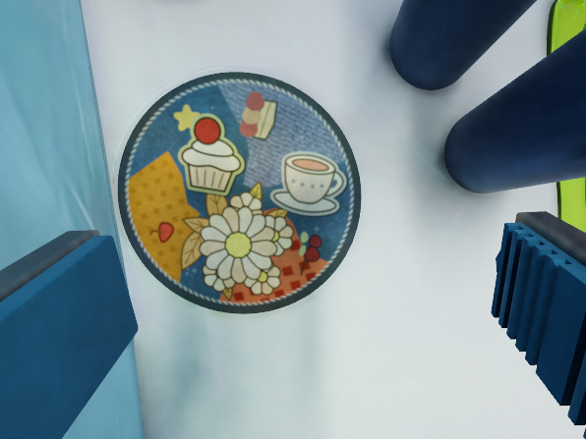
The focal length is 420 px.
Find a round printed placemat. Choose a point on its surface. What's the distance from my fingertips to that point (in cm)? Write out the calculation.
Where the fingertips would meet: at (313, 275), depth ≈ 8.4 cm
Round printed placemat: at (215, 145), depth ≈ 31.2 cm
Ahead = object depth - fingertip depth = 31.2 - 8.4 = 22.8 cm
Right of the fingertips ≈ -8.6 cm
Down from the fingertips ≈ -10.0 cm
Total distance = √(ahead² + right² + down²) = √(22.8² + (-8.6)² + (-10.0)²) = 26.3 cm
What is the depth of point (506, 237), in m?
0.08
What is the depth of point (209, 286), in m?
0.33
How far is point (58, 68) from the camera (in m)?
0.25
